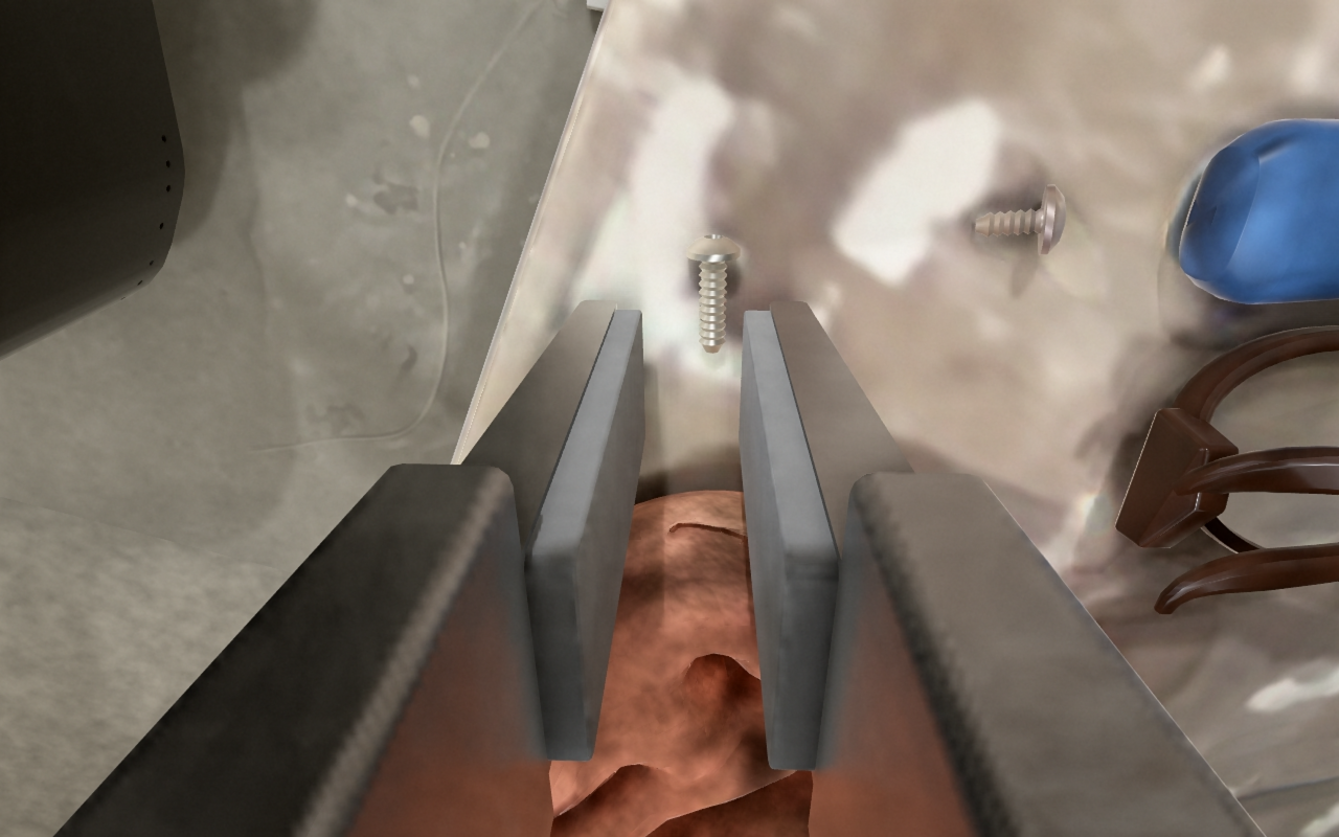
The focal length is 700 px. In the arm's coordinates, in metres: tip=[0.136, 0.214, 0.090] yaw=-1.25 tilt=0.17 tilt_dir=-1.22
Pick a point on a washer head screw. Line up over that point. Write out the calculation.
Washer head screw: at (1052, 217)
Spot straight below the gripper: (681, 347)
Gap right in the picture: about 0.044 m
Gap up in the picture: about 0.017 m
Picture right, in the arm's axes = (cos(yaw), sin(yaw)) = (cos(-1.25), sin(-1.25)) = (0.315, -0.949)
Picture up, in the arm's axes = (-sin(yaw), cos(yaw)) = (0.949, 0.315)
Move = gap right * picture right + gap up * picture up = 0.044 * (0.315, -0.949) + 0.017 * (0.949, 0.315) = (0.030, -0.036) m
New position = tip + move = (0.136, 0.214) + (0.030, -0.036) = (0.166, 0.178) m
Length of the move = sqrt(0.030^2 + (-0.036)^2) = 0.047 m
Lined up to begin with (within 0.02 m)? 0.047 >= 0.02, so no
